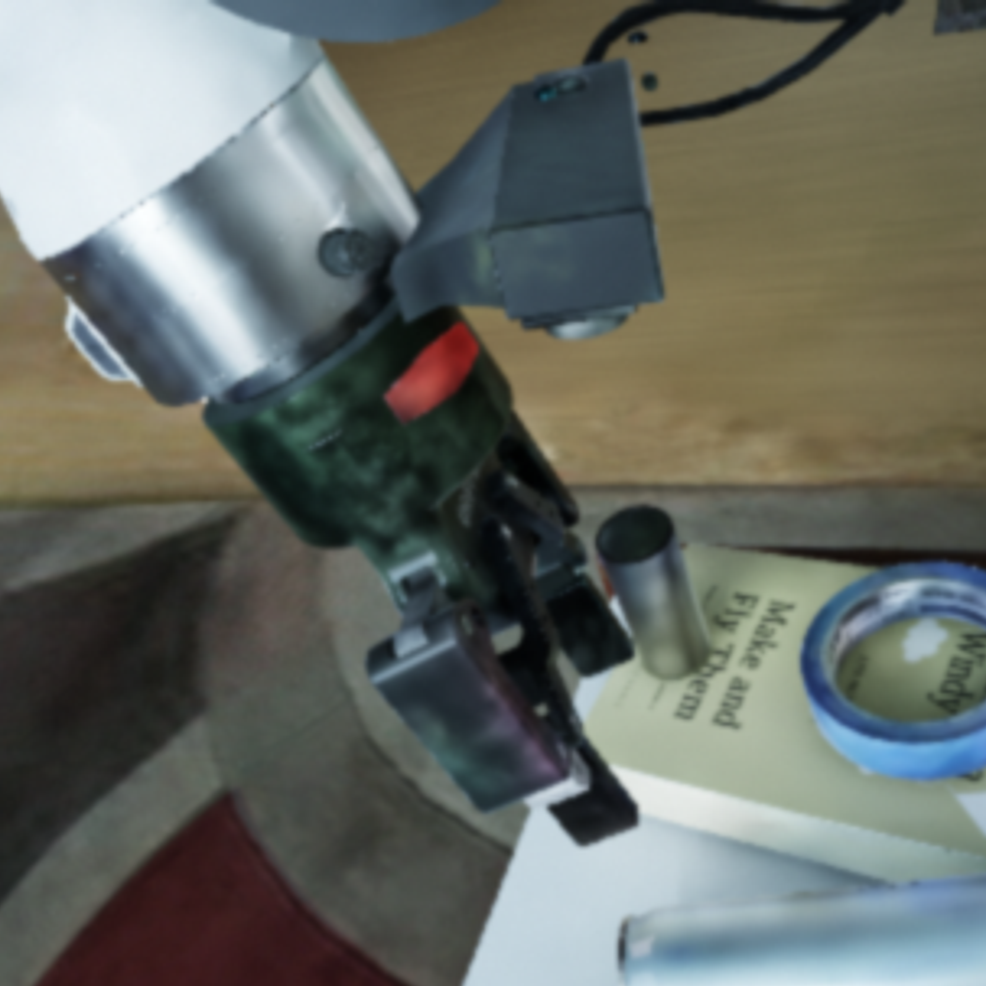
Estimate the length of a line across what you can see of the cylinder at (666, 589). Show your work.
Actual size ≈ 3.3 cm
Opposite edges: (618, 606), (692, 580)
Size in the image = √((692 - 618)² + (606 - 580)²) = 78 px
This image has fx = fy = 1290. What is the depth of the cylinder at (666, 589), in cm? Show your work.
Distance = focal length · actual size / size in the image = 1290 · 3.3 / 78 = 54.6 cm
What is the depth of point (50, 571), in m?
1.59
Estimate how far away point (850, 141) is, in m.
1.76
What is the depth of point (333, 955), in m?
1.06
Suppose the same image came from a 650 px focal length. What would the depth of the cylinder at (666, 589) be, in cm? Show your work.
Distance = focal length · actual size / size in the image = 650 · 3.3 / 78 = 27.5 cm
